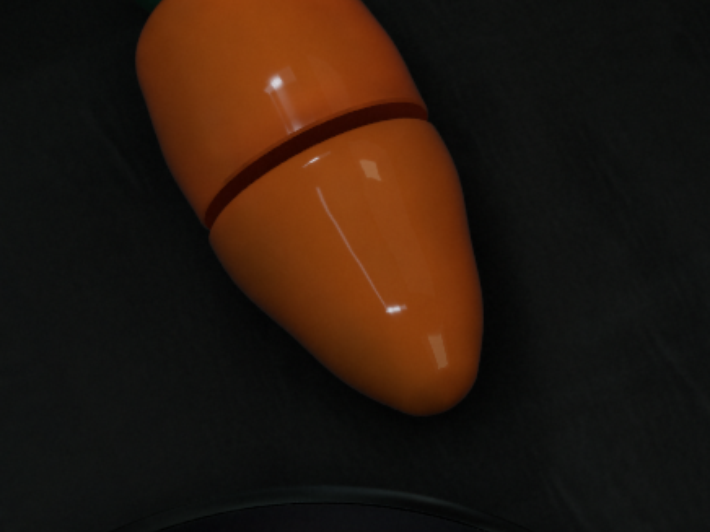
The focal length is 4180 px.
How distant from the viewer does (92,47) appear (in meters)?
0.607

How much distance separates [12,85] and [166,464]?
6.6 centimetres

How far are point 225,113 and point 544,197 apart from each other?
0.181ft

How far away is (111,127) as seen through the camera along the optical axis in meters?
0.600

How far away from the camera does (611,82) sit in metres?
0.605

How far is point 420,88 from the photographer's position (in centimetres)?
60.4

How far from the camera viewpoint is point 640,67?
606mm

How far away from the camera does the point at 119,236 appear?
59.1 centimetres

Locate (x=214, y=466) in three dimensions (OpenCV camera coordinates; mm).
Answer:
(-19, 27, 573)

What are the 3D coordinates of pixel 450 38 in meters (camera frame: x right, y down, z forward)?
(0.014, -0.033, 0.608)

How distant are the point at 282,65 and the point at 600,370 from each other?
63mm

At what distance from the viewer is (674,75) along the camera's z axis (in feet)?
1.985

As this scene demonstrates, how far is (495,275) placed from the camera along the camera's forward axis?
0.588 meters

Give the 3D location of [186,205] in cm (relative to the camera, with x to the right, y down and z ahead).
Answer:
(-2.4, -0.9, 59.4)

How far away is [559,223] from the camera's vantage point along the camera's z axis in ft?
1.944
